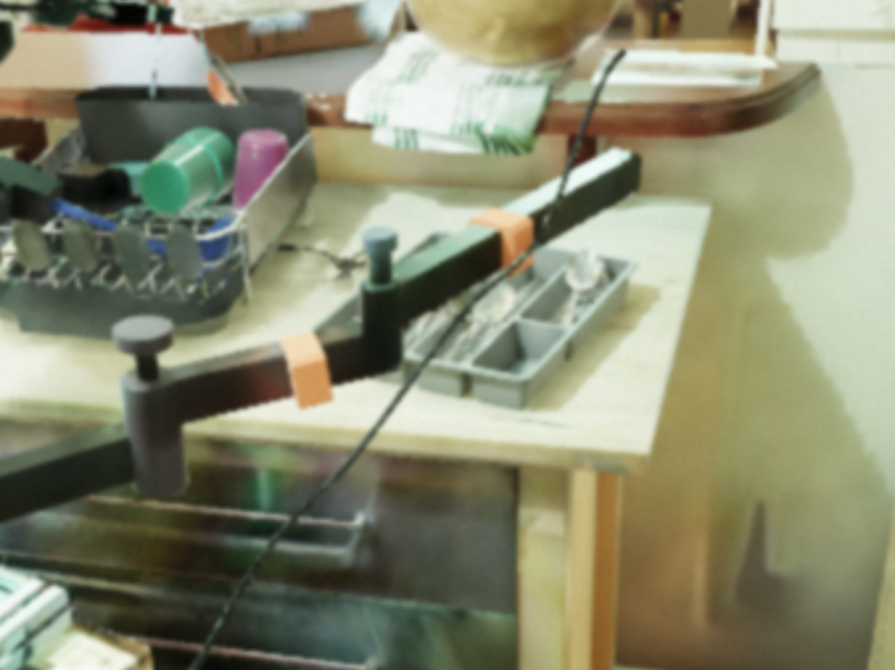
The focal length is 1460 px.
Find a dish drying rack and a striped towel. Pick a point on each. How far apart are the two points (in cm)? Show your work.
Dish drying rack: at (51, 294), depth ≈ 172.3 cm
Striped towel: at (431, 117), depth ≈ 177.8 cm
Offset in the image plane ≈ 50.4 cm
Depth offset = 177.8 - 172.3 = 5.5 cm
Straight-line distance = √(offset in the image plane² + depth offset²) = √(50.4² + 5.5²) = 50.7 cm
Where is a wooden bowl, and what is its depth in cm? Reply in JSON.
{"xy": [484, 3], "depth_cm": 171.7}
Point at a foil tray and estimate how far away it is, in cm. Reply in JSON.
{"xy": [220, 6], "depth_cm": 191.6}
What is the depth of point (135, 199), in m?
1.934
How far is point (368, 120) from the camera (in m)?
1.796
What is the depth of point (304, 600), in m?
1.629
